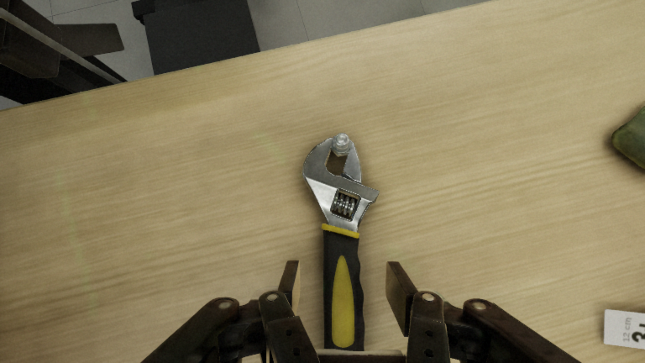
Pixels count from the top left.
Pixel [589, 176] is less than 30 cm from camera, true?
Yes

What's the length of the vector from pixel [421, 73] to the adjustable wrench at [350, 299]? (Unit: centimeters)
17.6 cm

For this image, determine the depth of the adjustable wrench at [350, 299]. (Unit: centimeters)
17.4 cm

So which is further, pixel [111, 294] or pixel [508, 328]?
Pixel [111, 294]

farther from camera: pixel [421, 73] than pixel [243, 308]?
Yes

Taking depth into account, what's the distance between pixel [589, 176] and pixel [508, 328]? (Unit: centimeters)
18.0 cm

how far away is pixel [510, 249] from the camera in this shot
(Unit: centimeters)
19.5 cm

